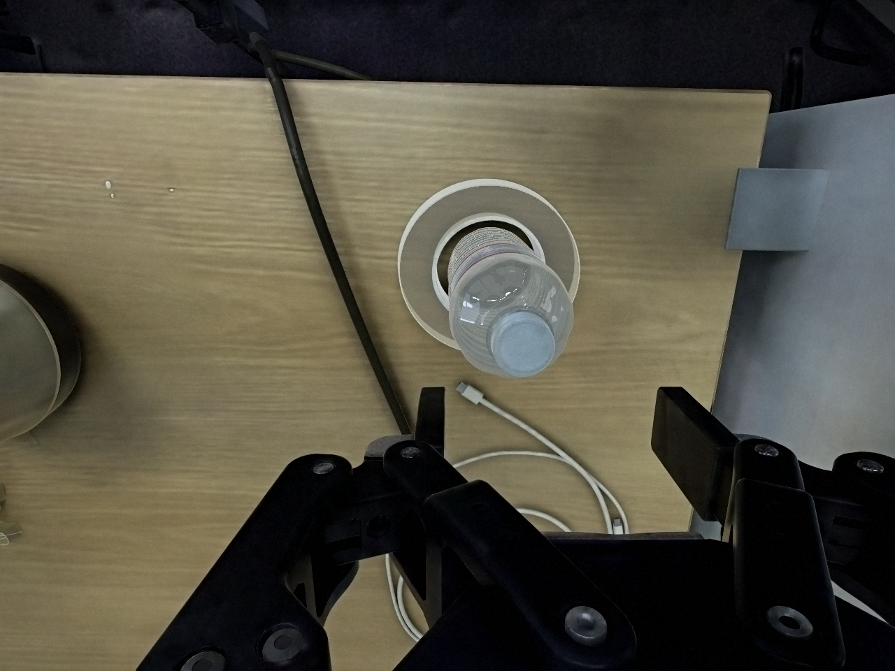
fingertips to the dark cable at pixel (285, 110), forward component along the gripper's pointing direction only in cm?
23.2 centimeters along the approach axis.
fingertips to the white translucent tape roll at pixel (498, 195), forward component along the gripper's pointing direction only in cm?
22.4 centimeters along the approach axis.
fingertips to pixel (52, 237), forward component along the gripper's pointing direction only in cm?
25.3 centimeters along the approach axis.
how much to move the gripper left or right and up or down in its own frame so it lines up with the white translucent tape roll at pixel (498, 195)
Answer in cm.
Go 0.4 centimeters right and 5.3 centimeters up.
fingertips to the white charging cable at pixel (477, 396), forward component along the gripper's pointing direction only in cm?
24.7 centimeters along the approach axis.
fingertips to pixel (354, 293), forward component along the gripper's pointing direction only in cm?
25.3 centimeters along the approach axis.
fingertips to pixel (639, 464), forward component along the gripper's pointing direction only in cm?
25.3 centimeters along the approach axis.
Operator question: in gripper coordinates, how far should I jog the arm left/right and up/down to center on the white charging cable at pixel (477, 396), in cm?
It's 0.7 centimeters left and 10.8 centimeters down in the gripper's frame.
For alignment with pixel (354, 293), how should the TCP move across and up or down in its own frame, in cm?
Aligning the claw with pixel (354, 293) in the gripper's own frame takes 10.4 centimeters left and 2.3 centimeters down.
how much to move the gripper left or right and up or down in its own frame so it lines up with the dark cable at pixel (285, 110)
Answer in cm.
It's 13.9 centimeters left and 10.7 centimeters up.
